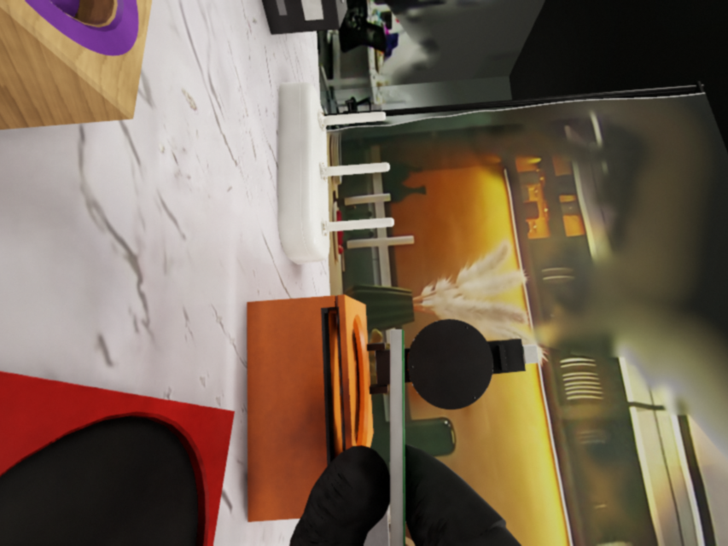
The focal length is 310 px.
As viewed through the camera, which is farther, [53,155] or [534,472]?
[534,472]

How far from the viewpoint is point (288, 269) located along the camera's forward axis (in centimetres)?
36.3

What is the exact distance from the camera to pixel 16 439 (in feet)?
0.291

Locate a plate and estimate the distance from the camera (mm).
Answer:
(398, 349), 91 mm

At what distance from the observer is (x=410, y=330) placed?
797mm

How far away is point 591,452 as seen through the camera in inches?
26.84

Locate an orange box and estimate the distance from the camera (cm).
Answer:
(312, 380), 23.9 cm

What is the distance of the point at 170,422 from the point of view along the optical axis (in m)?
0.142

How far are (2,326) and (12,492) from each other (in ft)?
0.152

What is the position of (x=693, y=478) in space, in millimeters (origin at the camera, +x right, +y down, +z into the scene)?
(747, 465, 644)

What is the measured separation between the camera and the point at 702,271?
2.438ft

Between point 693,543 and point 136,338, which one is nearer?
point 136,338

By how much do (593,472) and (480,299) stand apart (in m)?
0.463

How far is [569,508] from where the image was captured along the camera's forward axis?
0.663 metres

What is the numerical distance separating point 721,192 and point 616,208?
0.977 feet

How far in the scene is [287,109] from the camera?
1.206 feet

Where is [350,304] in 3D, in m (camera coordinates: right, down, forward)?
(-0.010, 0.027, 0.272)

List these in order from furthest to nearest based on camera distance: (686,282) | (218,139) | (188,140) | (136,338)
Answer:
1. (686,282)
2. (218,139)
3. (188,140)
4. (136,338)

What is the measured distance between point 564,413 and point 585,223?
498 millimetres
